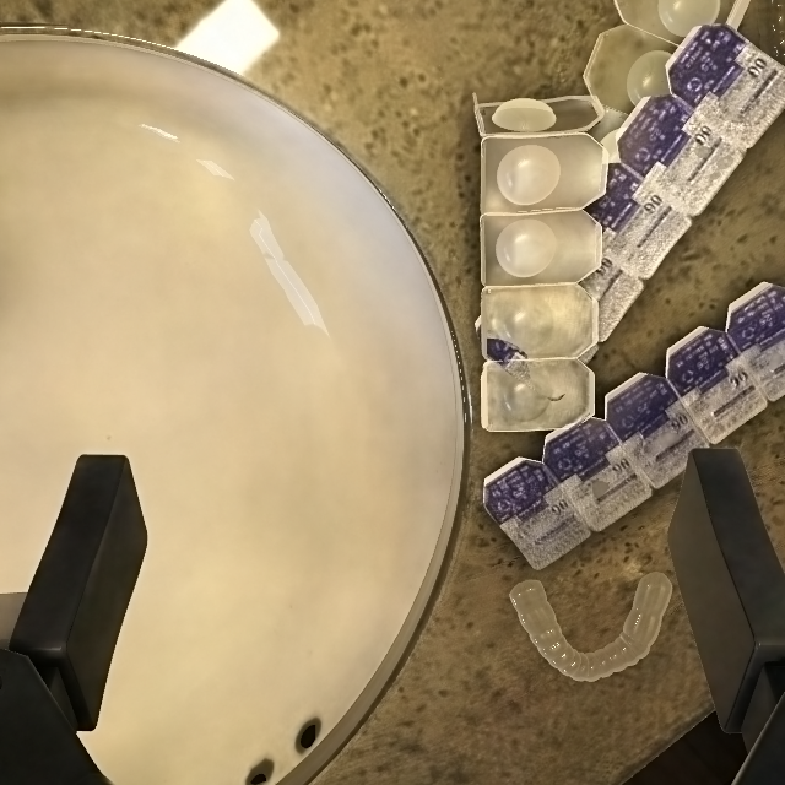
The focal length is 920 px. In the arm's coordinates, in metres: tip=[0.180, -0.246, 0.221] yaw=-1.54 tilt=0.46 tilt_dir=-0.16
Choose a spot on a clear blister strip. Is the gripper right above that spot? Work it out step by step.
Clear blister strip: pixel (535, 294)
Spot straight below the gripper: (341, 267)
Error right in the image ≈ 0.071 m
Error up in the image ≈ -0.001 m
Image right, in the arm's axes = (cos(yaw), sin(yaw)) = (cos(-1.54), sin(-1.54)) = (0.031, -1.000)
Image up, in the arm's axes = (-sin(yaw), cos(yaw)) = (1.000, 0.031)
Move = error right × image right + error up × image up = 0.071 × (0.031, -1.000) + (-0.001) × (1.000, 0.031) = (0.001, -0.071) m
New position = tip + move = (0.180, -0.246) + (0.001, -0.071) = (0.181, -0.317) m
Length of the move = √(0.001² + (-0.071)²) = 0.071 m
Lined up (within 0.02 m)? 0.071 ≥ 0.02, so no
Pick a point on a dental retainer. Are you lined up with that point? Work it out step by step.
Dental retainer: pixel (613, 658)
Spot straight below the gripper: (341, 267)
Error right in the image ≈ 0.111 m
Error up in the image ≈ -0.157 m
Image right, in the arm's axes = (cos(yaw), sin(yaw)) = (cos(-1.54), sin(-1.54)) = (0.031, -1.000)
Image up, in the arm's axes = (-sin(yaw), cos(yaw)) = (1.000, 0.031)
Move = error right × image right + error up × image up = 0.111 × (0.031, -1.000) + (-0.157) × (1.000, 0.031) = (-0.154, -0.116) m
New position = tip + move = (0.180, -0.246) + (-0.154, -0.116) = (0.026, -0.362) m
Length of the move = √((-0.154)² + (-0.116)²) = 0.193 m
Lined up (within 0.02 m)? 0.193 ≥ 0.02, so no
